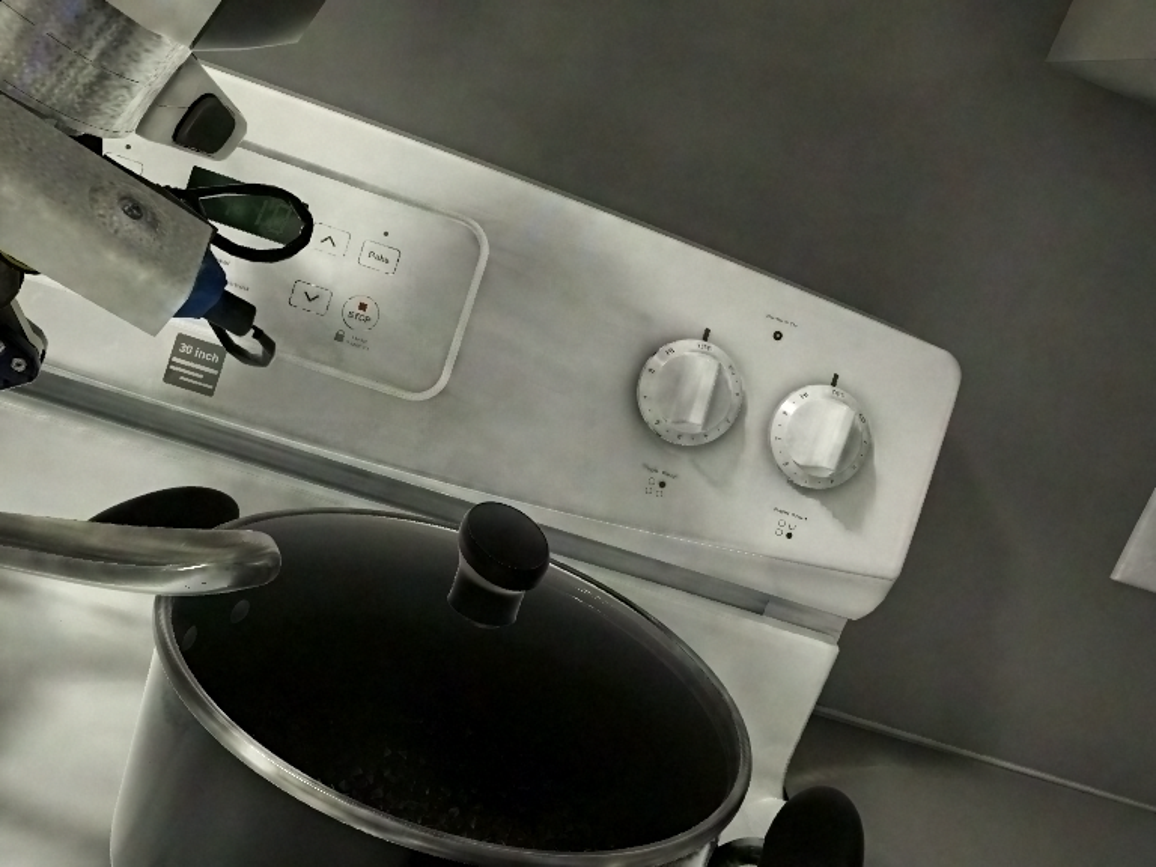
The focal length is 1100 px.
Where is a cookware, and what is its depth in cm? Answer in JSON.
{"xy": [520, 703], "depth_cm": 36.9}
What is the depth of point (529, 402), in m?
0.557
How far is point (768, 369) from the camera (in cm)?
57.4
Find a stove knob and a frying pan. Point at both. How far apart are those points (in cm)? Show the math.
Stove knob: pixel (818, 437), depth ≈ 55.9 cm
Frying pan: pixel (170, 569), depth ≈ 25.8 cm
Difference across the image ≈ 21.9 cm
Depth difference = 55.9 − 25.8 = 30.1 cm
Straight-line distance = √(difference across the image² + depth difference²) = √(21.9² + 30.1²) = 37.2 cm
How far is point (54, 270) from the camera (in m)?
0.323
